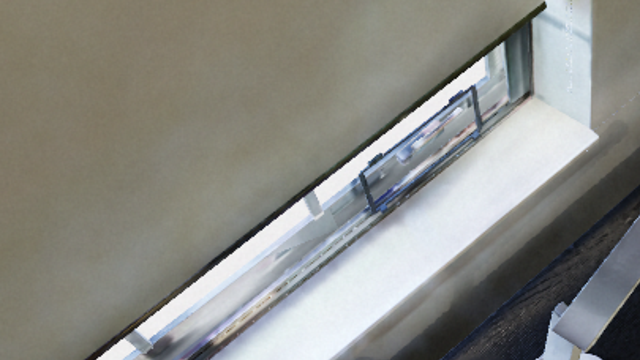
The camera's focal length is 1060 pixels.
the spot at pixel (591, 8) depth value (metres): 1.49
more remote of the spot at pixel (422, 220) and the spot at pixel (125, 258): spot at pixel (422, 220)
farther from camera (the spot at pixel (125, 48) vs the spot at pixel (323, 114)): spot at pixel (323, 114)
